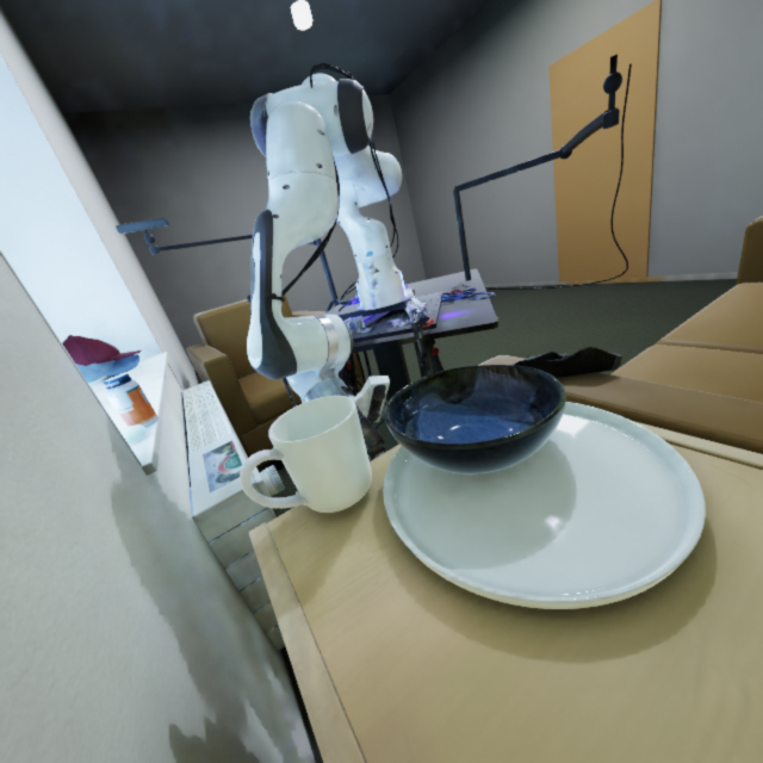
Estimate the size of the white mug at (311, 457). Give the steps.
True span: about 12.2 cm
Opposite edges: (239, 475), (365, 445)
Span in pixels = sqrt((365 - 239)^2 + (475 - 445)^2) = 130 px
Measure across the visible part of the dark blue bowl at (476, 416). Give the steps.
True span: about 16.9 cm
Opposite edges: (385, 419), (560, 419)
Span in pixels = 560 - 385 = 175 px
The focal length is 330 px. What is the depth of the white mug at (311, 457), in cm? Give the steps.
Depth = focal length * true span / span in pixels = 330 * 12.2 / 130 = 31.0 cm
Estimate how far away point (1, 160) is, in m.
1.153
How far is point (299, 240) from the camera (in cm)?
51.7
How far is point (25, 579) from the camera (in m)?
0.192
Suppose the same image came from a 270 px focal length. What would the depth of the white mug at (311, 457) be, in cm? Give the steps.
Depth = focal length * true span / span in pixels = 270 * 12.2 / 130 = 25.3 cm
